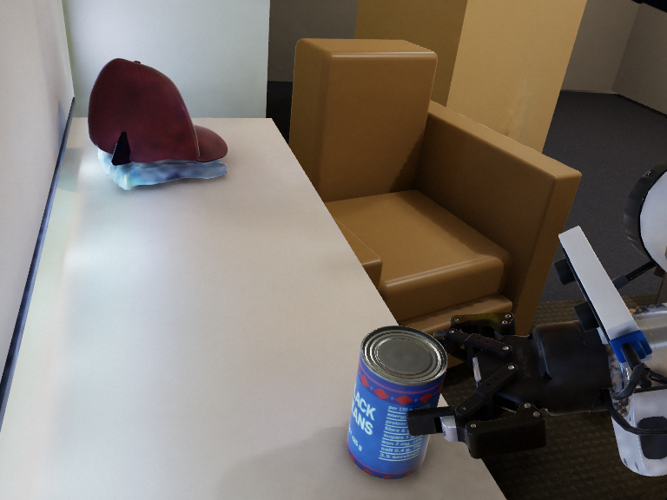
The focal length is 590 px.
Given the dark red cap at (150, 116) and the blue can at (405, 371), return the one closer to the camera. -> blue can
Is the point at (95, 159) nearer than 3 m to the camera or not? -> Yes.
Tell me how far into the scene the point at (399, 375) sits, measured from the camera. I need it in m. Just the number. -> 0.466
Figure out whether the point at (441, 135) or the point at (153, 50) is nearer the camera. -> point at (153, 50)
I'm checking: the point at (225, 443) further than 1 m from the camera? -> No.
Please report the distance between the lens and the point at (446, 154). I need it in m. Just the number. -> 1.826
